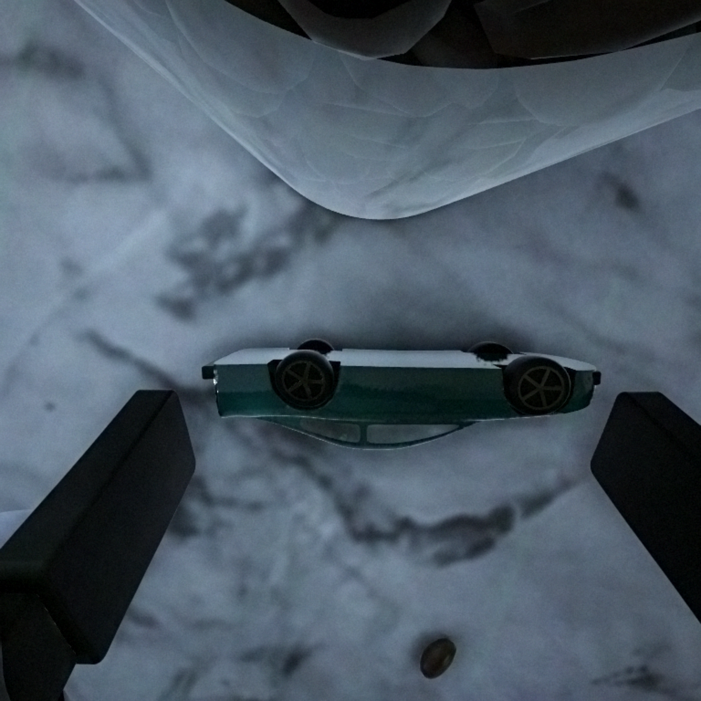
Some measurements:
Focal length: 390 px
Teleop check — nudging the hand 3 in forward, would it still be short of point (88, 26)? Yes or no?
No.

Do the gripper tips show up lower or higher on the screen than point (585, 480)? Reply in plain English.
In the frame, the gripper tips appear higher than point (585, 480).

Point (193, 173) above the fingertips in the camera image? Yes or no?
Yes.

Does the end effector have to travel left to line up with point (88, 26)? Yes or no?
Yes.

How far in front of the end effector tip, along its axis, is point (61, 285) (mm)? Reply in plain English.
The gripper's remaining advance to be level with point (61, 285) is 11 mm.

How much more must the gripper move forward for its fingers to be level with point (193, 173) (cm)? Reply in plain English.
The along-axis distance from the fingertips to point (193, 173) works out to 2.0 cm.

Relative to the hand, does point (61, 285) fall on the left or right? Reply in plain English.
In the photo, point (61, 285) is found to the left of the gripper.

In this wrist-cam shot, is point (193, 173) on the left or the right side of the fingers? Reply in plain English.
To line up with point (193, 173), the gripper must shift left.

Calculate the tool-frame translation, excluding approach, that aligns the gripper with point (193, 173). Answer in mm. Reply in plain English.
Aligning the claw with point (193, 173) in the gripper's frame takes 45 mm left and 46 mm up.

